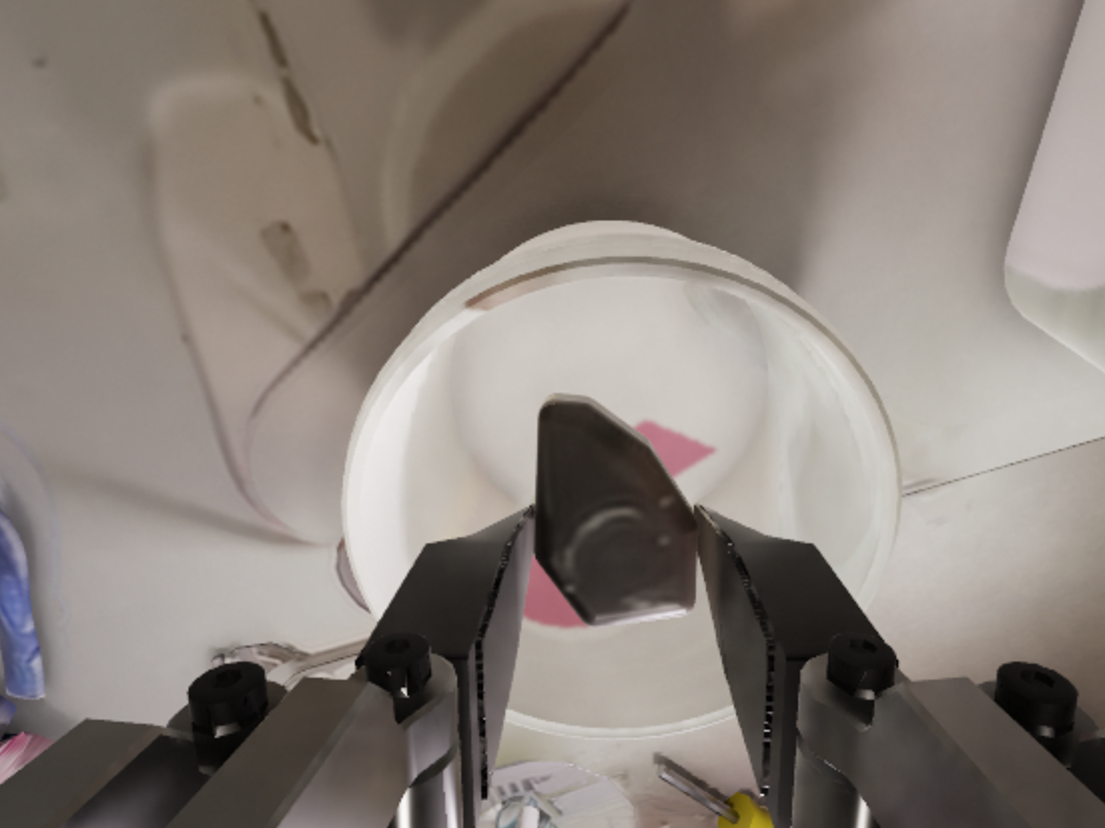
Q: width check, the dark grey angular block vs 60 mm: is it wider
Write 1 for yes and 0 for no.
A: 0
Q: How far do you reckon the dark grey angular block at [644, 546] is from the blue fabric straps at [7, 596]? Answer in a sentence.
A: My estimate is 199 mm.
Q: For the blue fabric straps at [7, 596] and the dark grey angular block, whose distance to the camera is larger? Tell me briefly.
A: the blue fabric straps
